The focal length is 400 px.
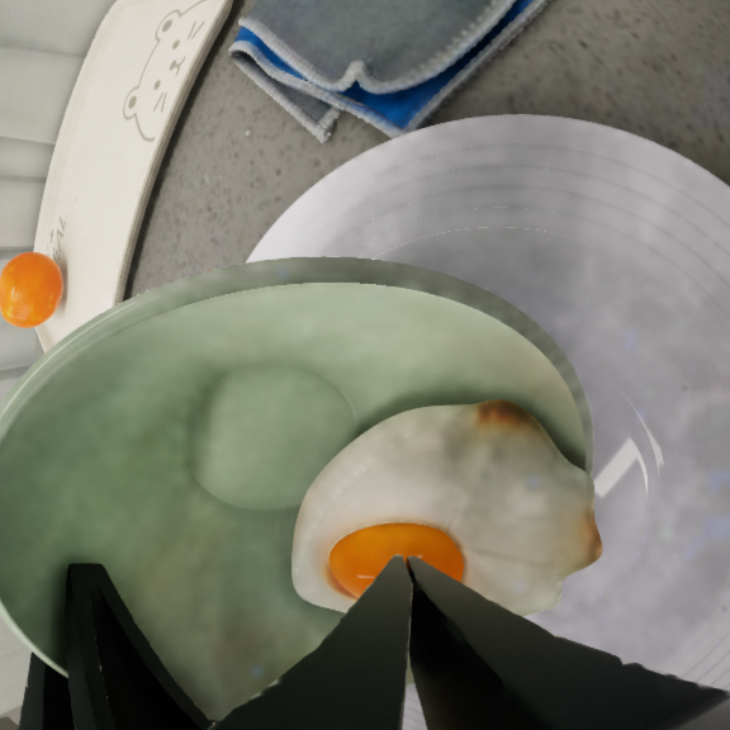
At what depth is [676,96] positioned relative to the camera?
7.9 centimetres

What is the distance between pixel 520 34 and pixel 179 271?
0.663 ft

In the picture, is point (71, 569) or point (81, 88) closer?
point (71, 569)

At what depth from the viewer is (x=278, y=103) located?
158mm

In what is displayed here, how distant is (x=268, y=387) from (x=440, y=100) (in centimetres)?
11.1

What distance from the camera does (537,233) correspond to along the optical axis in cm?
8.8

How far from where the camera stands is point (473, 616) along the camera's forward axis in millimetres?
41

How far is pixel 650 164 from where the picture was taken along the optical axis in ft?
0.215

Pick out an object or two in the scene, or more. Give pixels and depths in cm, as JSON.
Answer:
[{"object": "orange", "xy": [25, 292], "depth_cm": 27.3}]

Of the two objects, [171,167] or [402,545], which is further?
[171,167]

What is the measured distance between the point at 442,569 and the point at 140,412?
88 millimetres

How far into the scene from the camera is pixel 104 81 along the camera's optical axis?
260mm

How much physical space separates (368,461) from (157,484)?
6.4 cm

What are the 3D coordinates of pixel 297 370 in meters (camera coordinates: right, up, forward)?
(-0.020, -0.002, 0.116)

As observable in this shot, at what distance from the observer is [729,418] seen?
2.75 inches

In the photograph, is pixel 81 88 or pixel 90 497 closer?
pixel 90 497

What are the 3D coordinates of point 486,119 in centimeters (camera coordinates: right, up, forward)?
(2.9, 6.0, 8.3)

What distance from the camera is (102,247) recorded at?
261 mm
